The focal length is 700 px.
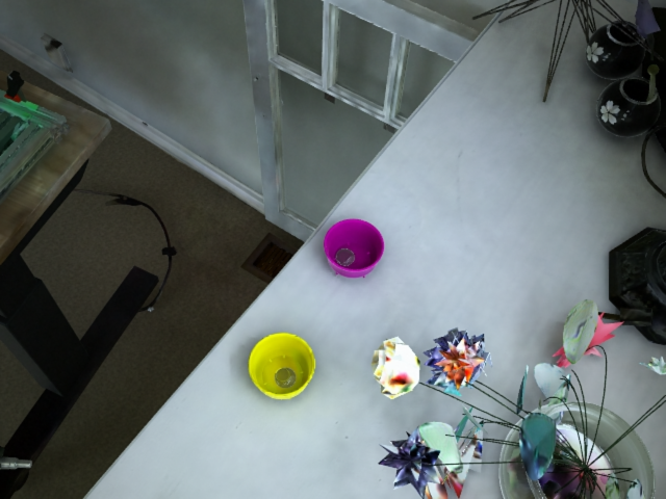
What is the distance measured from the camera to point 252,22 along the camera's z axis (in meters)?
1.296

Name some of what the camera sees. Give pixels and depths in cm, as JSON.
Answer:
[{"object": "yellow bowl", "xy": [274, 360], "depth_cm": 66.0}, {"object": "small black pot", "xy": [614, 108], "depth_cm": 78.0}, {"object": "starburst ornament", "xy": [547, 83], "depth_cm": 83.3}, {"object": "colourful paper flowers", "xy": [532, 461], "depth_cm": 50.6}]

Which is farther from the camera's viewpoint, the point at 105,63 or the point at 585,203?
the point at 105,63

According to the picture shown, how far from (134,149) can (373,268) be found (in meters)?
1.587

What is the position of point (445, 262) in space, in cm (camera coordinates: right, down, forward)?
(11.7, 1.3, 72.6)

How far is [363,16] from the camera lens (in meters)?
1.125

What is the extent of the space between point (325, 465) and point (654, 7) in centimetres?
68.9

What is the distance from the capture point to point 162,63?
1.771 metres

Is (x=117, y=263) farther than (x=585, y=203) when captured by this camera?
Yes

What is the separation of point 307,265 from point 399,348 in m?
0.228

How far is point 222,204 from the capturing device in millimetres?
2030

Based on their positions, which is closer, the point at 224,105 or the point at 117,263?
the point at 224,105

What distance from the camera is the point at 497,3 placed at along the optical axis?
1.057 meters

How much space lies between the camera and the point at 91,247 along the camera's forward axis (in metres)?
1.944

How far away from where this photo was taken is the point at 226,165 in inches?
77.42

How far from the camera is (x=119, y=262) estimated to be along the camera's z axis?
192.4cm

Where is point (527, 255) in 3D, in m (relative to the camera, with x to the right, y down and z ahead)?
(0.203, 0.006, 0.734)

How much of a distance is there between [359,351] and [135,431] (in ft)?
3.905
